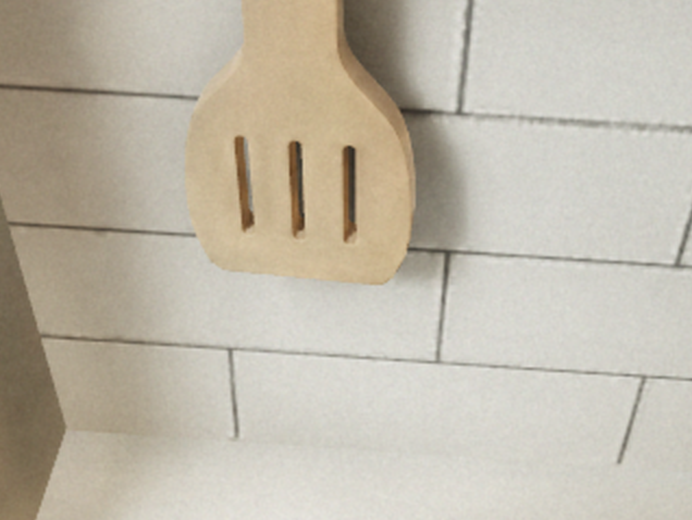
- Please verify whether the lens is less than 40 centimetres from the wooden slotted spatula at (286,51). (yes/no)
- yes
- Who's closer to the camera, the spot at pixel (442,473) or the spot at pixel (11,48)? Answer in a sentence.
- Pretty sure it's the spot at pixel (11,48).
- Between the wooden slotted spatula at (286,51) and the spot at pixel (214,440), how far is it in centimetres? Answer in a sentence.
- They're about 14.5 centimetres apart.
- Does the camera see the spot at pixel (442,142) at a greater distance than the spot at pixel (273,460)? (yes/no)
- no
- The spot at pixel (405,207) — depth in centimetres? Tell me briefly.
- Somewhere near 20.3 centimetres.
